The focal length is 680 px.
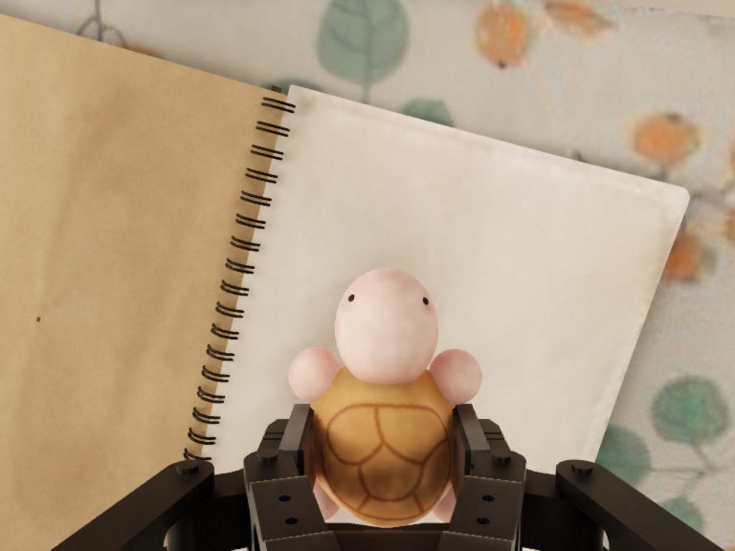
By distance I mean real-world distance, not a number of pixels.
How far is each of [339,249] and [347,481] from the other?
0.09m

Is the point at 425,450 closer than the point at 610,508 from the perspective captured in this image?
No

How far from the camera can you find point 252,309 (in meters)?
0.25

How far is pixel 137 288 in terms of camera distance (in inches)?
9.99

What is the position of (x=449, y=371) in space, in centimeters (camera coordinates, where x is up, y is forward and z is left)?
(-2.8, 19.8, -2.4)

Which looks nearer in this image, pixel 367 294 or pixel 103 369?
pixel 367 294

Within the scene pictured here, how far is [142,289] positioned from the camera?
0.833ft

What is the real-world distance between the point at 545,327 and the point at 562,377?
0.02 meters

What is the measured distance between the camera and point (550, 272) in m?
0.25

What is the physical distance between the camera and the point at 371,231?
24.6cm

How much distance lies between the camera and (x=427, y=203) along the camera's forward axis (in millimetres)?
246

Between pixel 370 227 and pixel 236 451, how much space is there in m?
0.10

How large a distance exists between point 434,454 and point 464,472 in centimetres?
1.5

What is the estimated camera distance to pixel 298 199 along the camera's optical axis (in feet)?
0.80

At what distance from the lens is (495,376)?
0.25 meters

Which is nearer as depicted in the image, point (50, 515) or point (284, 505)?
point (284, 505)

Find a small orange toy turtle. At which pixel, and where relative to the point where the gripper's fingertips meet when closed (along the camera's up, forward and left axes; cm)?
(397,450), offset (0.3, -2.2, -0.3)

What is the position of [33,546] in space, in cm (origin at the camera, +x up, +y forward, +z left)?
(-10.7, 26.8, 13.1)
